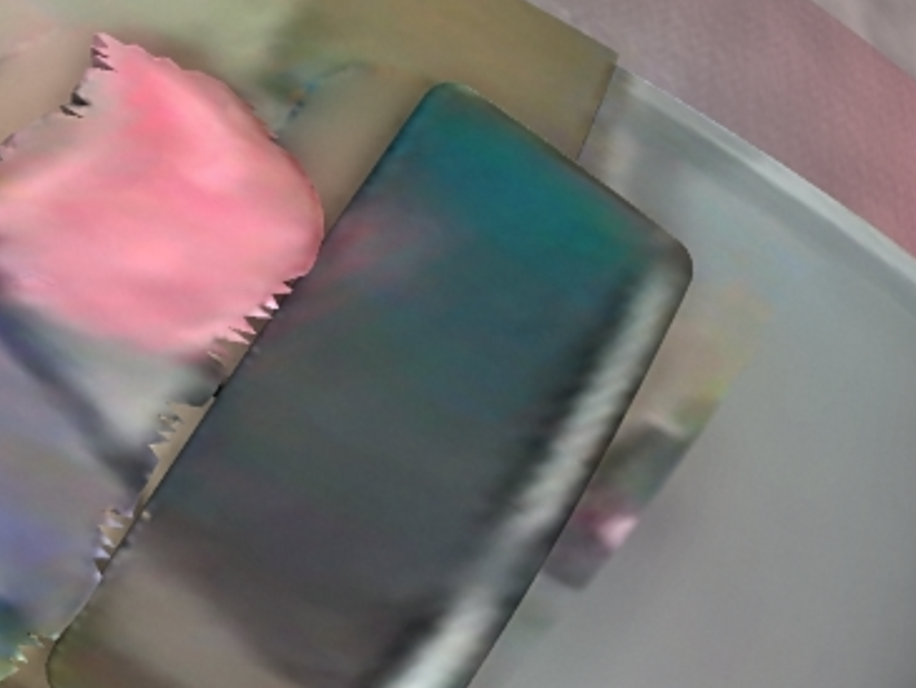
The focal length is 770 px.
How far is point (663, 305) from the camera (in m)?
0.17
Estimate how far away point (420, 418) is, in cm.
15.6
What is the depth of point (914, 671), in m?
0.16
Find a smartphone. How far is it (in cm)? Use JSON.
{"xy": [262, 679], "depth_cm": 13.3}
